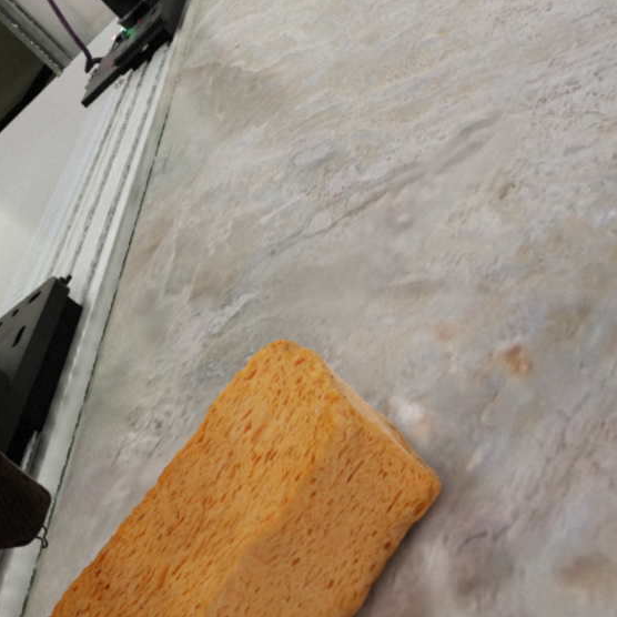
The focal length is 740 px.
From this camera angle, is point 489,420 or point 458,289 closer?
point 489,420

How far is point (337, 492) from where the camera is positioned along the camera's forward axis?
15.1cm

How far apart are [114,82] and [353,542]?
67.2cm

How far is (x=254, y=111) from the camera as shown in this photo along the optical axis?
0.421 m

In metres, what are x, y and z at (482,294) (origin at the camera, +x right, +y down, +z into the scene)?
(0.046, -0.004, 0.197)

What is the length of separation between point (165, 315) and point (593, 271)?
0.649ft

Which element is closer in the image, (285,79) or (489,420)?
(489,420)

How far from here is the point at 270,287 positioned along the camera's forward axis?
27.8cm

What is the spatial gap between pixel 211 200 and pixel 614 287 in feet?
0.805

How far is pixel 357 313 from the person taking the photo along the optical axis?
0.753 feet

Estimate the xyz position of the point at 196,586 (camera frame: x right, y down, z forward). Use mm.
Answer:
(-23, 57, 149)

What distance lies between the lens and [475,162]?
0.239 m

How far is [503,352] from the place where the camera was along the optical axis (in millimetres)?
179

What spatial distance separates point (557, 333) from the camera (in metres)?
0.171

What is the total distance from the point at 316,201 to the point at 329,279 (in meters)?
0.055

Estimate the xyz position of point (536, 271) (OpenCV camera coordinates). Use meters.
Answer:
(0.057, -0.009, 0.189)

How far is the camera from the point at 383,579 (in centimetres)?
15.9

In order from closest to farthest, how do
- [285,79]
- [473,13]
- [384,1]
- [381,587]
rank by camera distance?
1. [381,587]
2. [473,13]
3. [384,1]
4. [285,79]

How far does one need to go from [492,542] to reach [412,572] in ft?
0.063

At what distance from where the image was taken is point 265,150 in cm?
37.1

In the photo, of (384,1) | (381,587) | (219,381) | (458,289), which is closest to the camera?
(381,587)

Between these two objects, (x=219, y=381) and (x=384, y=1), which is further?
(x=384, y=1)

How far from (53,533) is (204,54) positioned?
0.427 meters
